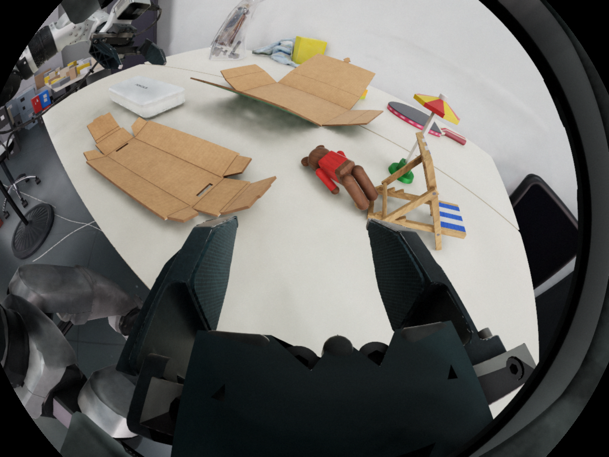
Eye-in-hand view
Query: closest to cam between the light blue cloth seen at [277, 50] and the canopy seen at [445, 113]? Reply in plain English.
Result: In this photo, of the light blue cloth seen at [277, 50] and the canopy seen at [445, 113], the one closer to the camera is the canopy.
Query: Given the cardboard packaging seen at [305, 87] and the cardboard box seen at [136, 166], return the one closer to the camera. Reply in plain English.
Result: Of the two, the cardboard packaging seen at [305, 87] and the cardboard box seen at [136, 166], the one nearest the camera is the cardboard box.
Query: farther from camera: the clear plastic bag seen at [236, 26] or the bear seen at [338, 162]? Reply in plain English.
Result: Between the bear seen at [338, 162] and the clear plastic bag seen at [236, 26], the one that lies farther from the camera is the clear plastic bag.
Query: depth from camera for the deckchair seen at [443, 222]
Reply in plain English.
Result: By my estimate, the deckchair seen at [443, 222] is 218 mm from the camera.
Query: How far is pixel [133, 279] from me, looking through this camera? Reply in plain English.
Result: The range from the camera to pixel [133, 279] is 834 mm.
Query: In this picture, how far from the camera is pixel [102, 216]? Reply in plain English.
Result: The photo places pixel [102, 216] at a depth of 164 mm.
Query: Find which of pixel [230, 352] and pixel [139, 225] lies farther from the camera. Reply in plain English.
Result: Of pixel [230, 352] and pixel [139, 225], the more remote from the camera is pixel [139, 225].
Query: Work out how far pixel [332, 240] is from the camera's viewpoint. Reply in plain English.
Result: In this image, the depth of pixel [332, 240] is roughly 207 mm.
